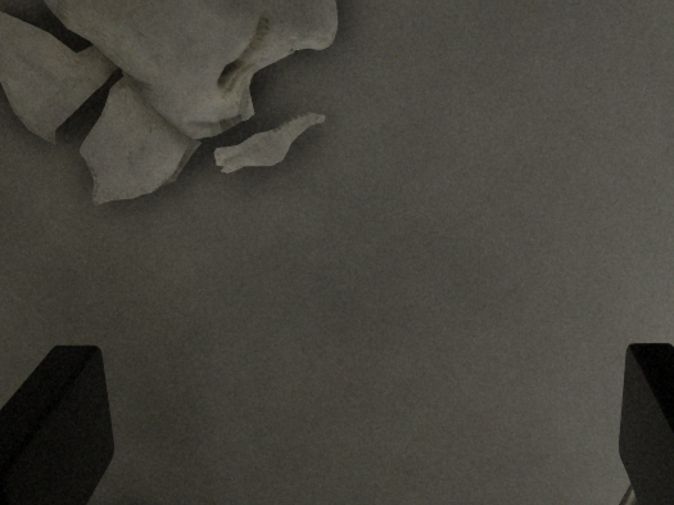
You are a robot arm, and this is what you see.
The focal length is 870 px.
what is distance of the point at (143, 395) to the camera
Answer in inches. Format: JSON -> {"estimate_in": 11.5}
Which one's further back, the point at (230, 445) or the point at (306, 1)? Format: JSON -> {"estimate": "point at (230, 445)"}
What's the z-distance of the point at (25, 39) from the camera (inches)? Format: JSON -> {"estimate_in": 10.1}
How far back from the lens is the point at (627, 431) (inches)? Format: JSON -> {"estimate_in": 5.4}
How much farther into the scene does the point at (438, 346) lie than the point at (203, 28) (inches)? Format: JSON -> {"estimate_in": 1.7}
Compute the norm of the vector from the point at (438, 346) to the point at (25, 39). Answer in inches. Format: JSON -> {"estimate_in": 6.0}
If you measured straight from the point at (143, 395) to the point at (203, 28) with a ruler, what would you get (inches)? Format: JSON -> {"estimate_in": 4.8}
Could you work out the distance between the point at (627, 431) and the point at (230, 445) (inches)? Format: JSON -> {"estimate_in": 7.1}
